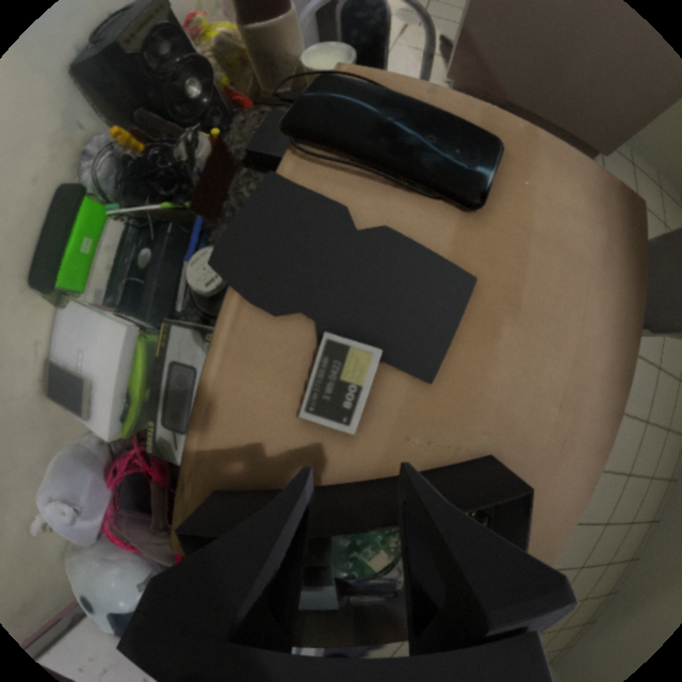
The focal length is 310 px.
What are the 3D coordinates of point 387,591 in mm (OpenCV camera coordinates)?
(31, 166, 152)

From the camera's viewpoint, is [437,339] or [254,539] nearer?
[254,539]

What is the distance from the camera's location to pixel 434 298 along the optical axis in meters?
0.168

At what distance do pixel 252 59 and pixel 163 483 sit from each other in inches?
30.00

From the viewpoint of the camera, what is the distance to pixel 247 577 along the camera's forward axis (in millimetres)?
43

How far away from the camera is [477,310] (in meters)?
0.169

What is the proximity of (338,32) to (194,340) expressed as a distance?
2.357ft

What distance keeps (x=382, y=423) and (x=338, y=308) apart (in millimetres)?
71

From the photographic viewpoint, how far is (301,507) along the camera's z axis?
8.3 centimetres

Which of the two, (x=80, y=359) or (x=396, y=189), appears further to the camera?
(x=80, y=359)

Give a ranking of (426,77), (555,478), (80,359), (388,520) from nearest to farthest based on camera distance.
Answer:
(388,520)
(555,478)
(80,359)
(426,77)

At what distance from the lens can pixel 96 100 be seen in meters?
0.254

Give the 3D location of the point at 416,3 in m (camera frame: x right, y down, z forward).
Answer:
(0.159, -0.714, 0.343)

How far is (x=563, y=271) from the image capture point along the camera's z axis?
0.166m

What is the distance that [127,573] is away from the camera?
1.233 ft

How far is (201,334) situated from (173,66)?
431mm

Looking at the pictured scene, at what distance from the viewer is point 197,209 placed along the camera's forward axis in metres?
0.418
